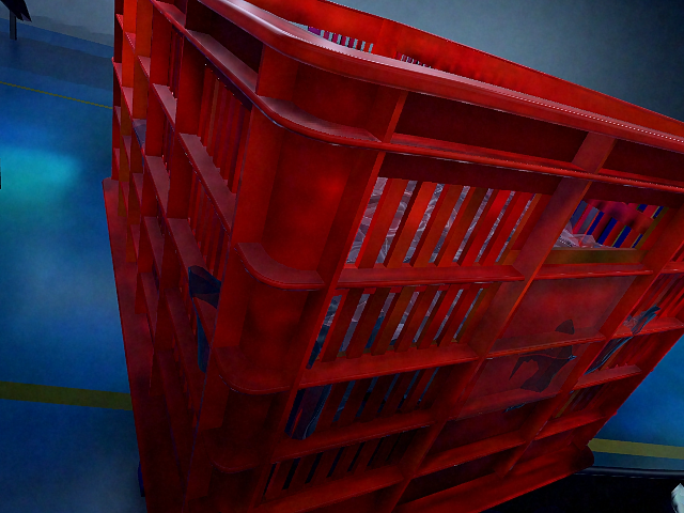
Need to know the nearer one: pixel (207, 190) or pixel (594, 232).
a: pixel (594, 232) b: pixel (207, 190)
b
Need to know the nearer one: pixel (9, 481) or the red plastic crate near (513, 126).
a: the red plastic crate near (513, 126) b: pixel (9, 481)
a
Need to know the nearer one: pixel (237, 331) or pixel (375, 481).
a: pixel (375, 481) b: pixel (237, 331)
b
